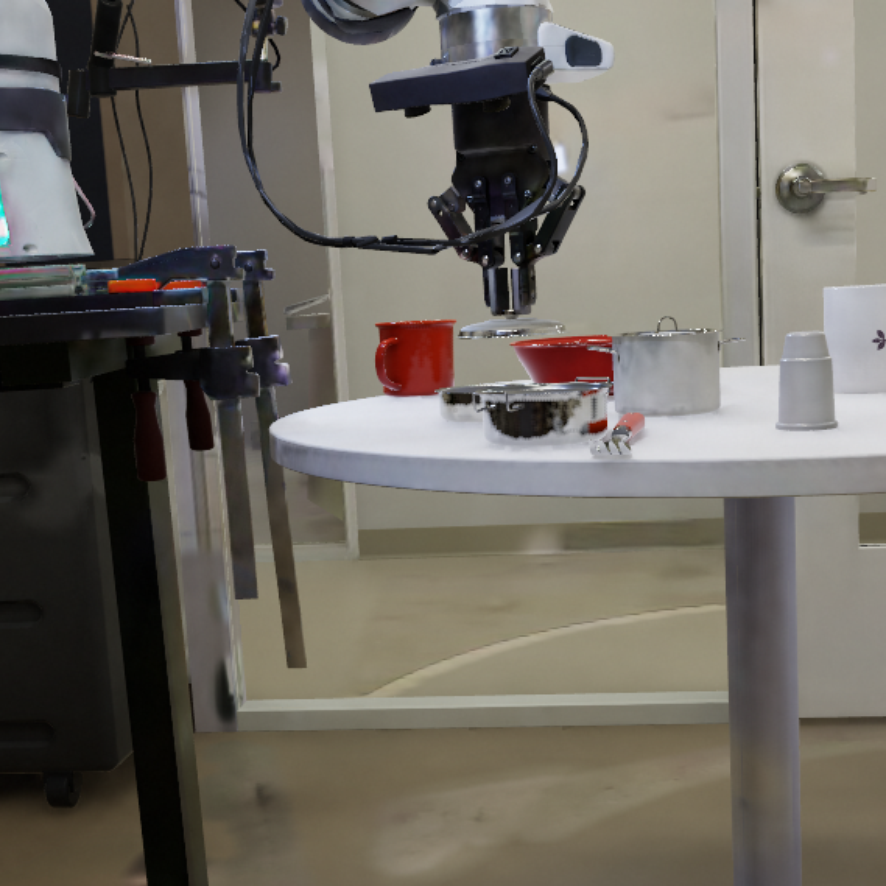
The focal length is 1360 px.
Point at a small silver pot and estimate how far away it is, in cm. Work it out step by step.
Location: (576, 421)
Endpoints: (482, 422), (607, 407)
Size in pixels = sqrt((607 - 482)**2 + (422 - 407)**2) = 126 px
True size ~ 9.0 cm
Distance = focal length * true size / size in pixels = 1360 * 9.0 / 126 = 97.1 cm
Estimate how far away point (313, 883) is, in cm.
200.7
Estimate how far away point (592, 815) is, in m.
2.213
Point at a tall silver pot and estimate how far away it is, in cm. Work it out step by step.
Location: (646, 372)
Endpoints: (666, 336), (669, 415)
Size in pixels = sqrt((669 - 666)**2 + (415 - 336)**2) = 79 px
True size ~ 6.5 cm
Distance = focal length * true size / size in pixels = 1360 * 6.5 / 79 = 111.9 cm
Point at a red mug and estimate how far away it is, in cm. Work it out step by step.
Location: (404, 352)
Endpoints: (415, 320), (415, 397)
Size in pixels = 397 - 320 = 77 px
True size ~ 8.3 cm
Distance = focal length * true size / size in pixels = 1360 * 8.3 / 77 = 146.6 cm
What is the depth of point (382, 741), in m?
2.637
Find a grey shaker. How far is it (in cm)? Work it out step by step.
Location: (805, 399)
Endpoints: (807, 332), (807, 431)
Size in pixels = 431 - 332 = 99 px
True size ~ 7.1 cm
Distance = focal length * true size / size in pixels = 1360 * 7.1 / 99 = 97.5 cm
